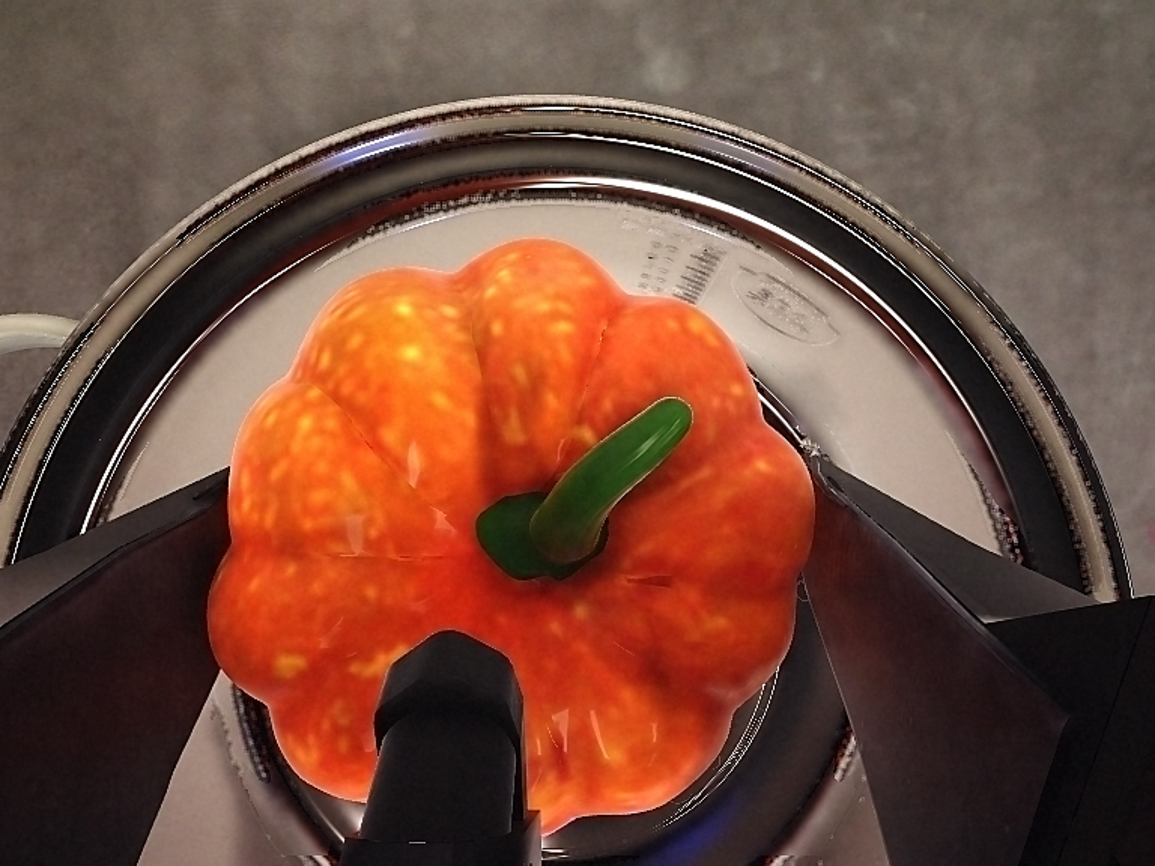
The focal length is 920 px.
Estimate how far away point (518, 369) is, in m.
0.105
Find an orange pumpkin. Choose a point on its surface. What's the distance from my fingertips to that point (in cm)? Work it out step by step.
Where the fingertips would meet: at (525, 488), depth ≈ 14.1 cm
Orange pumpkin: at (418, 445), depth ≈ 10.4 cm
Ahead = object depth - fingertip depth = 10.4 - 14.1 = -3.7 cm
Right of the fingertips ≈ -1.0 cm
Down from the fingertips ≈ -0.7 cm
Total distance = √(ahead² + right² + down²) = √((-3.7)² + (-1.0)² + (-0.7)²) = 3.9 cm
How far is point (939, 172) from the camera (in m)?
0.331
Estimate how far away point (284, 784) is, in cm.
26.4
